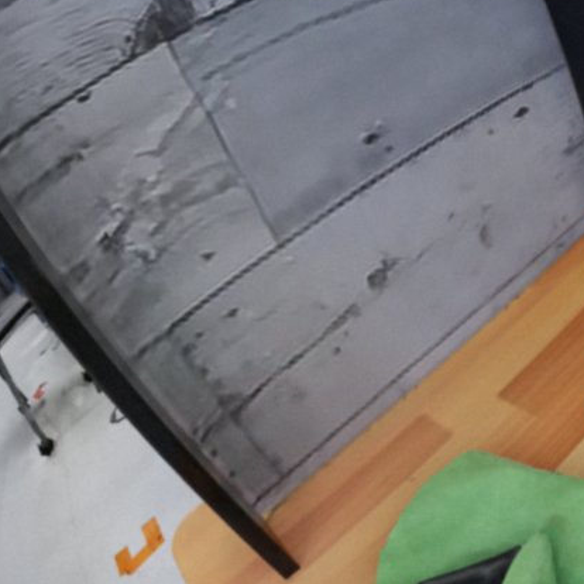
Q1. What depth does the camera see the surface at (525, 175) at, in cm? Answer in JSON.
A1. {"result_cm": 32.3}

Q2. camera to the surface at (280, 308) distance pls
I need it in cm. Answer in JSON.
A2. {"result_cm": 27.4}

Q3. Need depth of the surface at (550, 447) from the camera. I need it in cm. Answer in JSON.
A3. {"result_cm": 22.7}

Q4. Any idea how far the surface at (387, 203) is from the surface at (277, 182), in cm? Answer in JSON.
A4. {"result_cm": 6.3}

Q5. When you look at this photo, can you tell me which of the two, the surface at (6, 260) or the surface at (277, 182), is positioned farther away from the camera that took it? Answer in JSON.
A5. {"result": "surface at (277, 182)"}

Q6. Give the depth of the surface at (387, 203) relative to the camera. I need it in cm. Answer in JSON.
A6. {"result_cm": 28.8}

